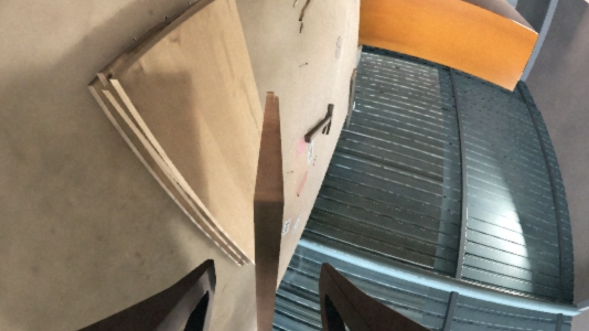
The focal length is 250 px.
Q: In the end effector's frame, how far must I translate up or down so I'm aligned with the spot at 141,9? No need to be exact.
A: 15cm up.
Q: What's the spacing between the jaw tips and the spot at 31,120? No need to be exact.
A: About 18cm.
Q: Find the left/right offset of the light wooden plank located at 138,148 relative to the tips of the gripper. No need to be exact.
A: 12cm to the left.
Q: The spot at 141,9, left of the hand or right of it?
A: Left.
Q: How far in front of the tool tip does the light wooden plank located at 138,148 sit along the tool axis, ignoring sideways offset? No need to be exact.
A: About 11cm.
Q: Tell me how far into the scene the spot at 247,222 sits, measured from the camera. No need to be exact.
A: About 40cm.
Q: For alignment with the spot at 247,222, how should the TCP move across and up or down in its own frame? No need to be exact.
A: 4cm to the left and 14cm down.
